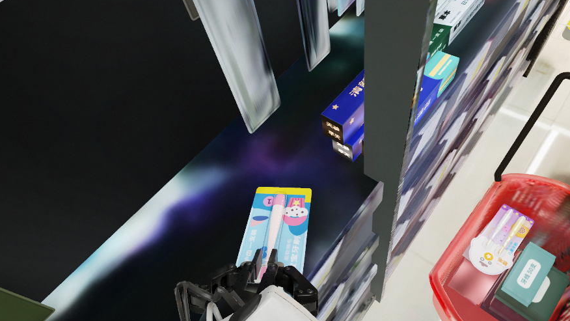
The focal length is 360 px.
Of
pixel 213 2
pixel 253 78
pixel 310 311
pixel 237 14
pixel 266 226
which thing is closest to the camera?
pixel 213 2

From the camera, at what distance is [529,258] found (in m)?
0.971

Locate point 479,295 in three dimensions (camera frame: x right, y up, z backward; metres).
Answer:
(0.534, -0.369, -0.979)

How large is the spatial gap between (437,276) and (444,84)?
49.4cm

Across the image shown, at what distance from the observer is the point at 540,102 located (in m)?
0.848

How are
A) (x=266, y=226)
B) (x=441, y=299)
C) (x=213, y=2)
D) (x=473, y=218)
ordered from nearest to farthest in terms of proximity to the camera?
1. (x=213, y=2)
2. (x=266, y=226)
3. (x=441, y=299)
4. (x=473, y=218)

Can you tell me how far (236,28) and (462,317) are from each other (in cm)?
116.5

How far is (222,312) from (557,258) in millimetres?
1150

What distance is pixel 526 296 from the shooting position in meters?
0.924

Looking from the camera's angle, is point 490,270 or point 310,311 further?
point 490,270

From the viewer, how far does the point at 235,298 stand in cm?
26.2

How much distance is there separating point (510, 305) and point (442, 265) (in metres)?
0.259

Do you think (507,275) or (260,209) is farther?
(507,275)

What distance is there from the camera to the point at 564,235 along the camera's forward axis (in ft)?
3.274

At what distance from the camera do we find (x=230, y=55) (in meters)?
0.291

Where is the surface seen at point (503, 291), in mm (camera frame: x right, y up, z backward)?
(579, -346, -944)

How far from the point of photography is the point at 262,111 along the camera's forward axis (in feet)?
1.180

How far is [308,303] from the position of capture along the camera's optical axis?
345 millimetres

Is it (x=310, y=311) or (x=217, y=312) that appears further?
(x=310, y=311)

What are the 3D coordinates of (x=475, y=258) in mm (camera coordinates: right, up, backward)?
(511, -264, -958)

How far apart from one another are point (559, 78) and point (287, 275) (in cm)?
81.9

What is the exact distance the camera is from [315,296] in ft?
1.131

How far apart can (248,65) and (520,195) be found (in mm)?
1002
